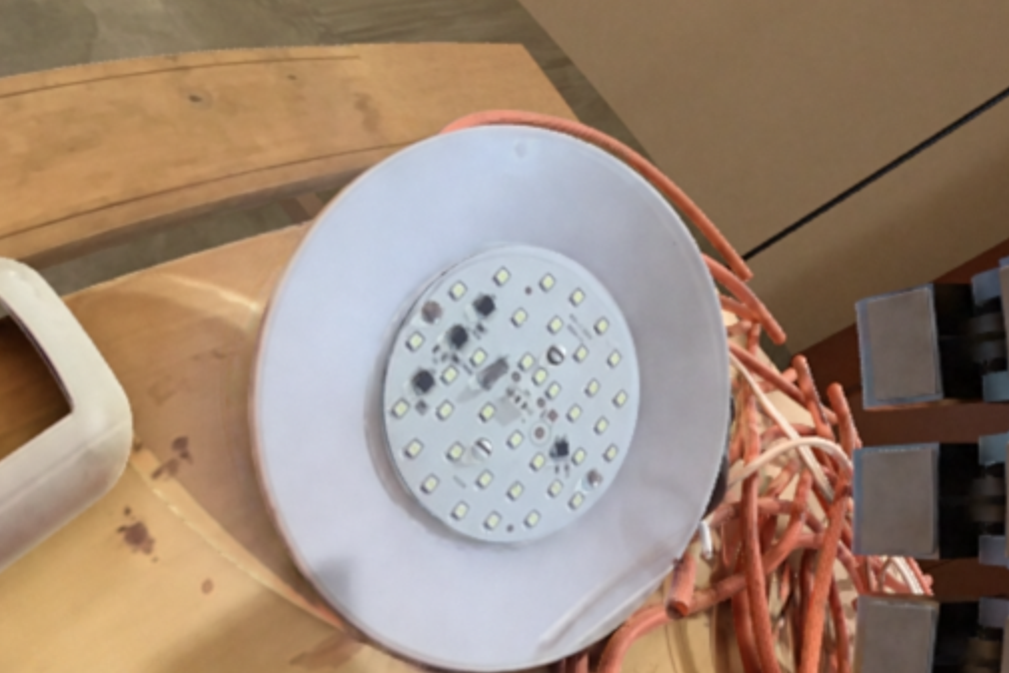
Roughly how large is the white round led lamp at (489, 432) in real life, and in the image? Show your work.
Physical size: about 15.2 cm
Endpoints: (489, 125), (489, 672)
Apparent size = 672 - 125 = 547 px
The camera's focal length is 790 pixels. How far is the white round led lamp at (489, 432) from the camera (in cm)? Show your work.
Distance = focal length * physical size / apparent size = 790 * 15.2 / 547 = 22.0 cm
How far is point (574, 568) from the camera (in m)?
0.232
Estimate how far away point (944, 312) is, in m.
0.158
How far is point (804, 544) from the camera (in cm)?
32.3
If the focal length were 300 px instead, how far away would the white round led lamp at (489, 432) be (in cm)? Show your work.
Distance = focal length * physical size / apparent size = 300 * 15.2 / 547 = 8.3 cm
